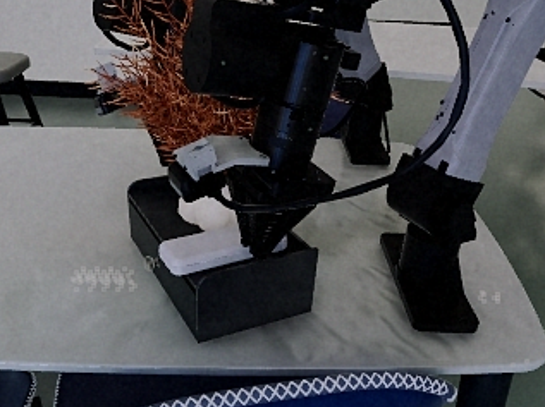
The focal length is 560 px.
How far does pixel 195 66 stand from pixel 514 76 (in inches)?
12.89

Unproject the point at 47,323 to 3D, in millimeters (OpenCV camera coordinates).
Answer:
(-245, 131, 583)

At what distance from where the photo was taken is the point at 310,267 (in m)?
0.601

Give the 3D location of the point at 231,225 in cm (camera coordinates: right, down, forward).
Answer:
(-4.8, 2.7, 63.7)

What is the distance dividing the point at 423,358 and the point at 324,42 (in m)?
0.326

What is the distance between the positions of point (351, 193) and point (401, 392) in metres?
0.155

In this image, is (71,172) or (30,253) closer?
(30,253)

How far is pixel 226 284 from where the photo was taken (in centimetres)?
55.3

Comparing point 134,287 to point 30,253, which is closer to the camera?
point 134,287

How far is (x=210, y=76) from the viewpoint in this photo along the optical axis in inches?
16.65

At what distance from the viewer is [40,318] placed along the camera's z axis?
0.590m

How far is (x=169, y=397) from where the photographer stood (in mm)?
881

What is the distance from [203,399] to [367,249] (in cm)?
43.8

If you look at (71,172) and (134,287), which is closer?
(134,287)

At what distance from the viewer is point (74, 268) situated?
2.238 ft

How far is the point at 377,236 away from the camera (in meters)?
0.803

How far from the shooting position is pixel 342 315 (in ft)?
2.077

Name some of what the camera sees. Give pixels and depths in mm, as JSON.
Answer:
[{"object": "white rounded rectangular block", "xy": [191, 261], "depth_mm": 556}, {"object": "reddish-brown artificial plant", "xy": [179, 114], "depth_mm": 592}]
